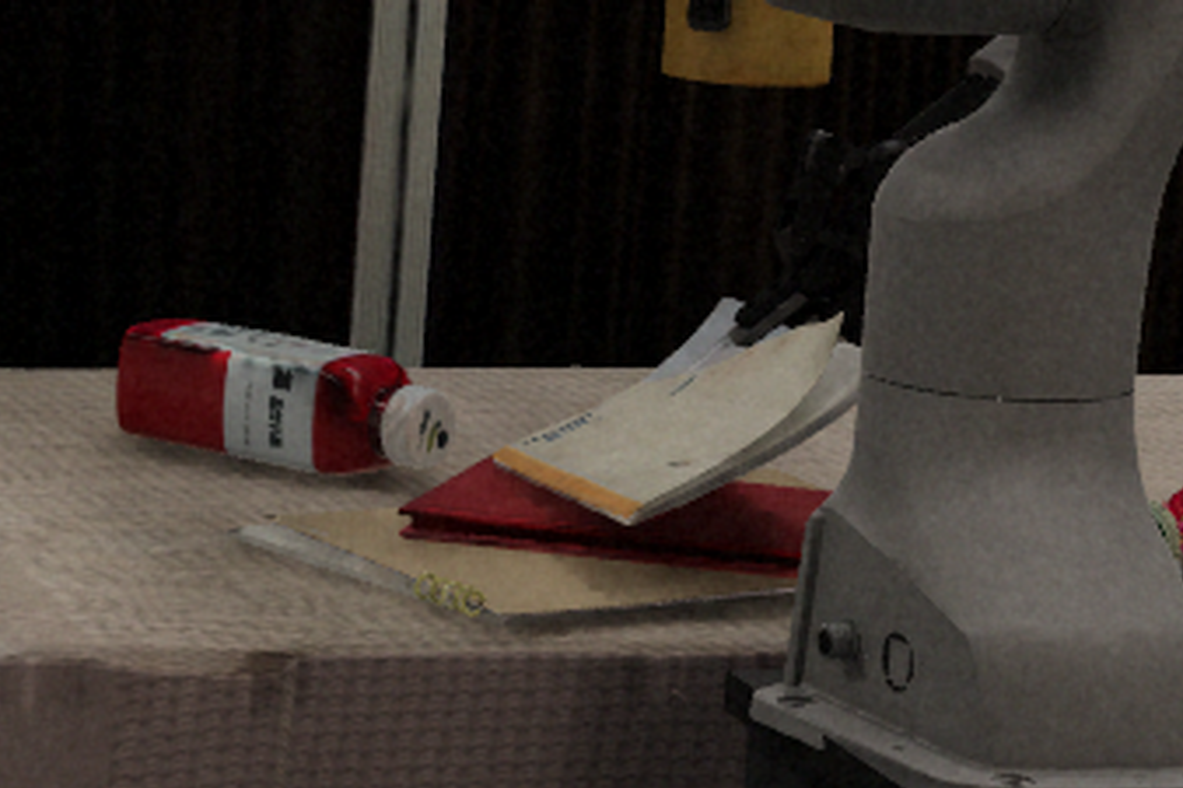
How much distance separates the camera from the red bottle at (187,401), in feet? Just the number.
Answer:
9
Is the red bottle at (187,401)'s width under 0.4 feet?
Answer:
Yes.
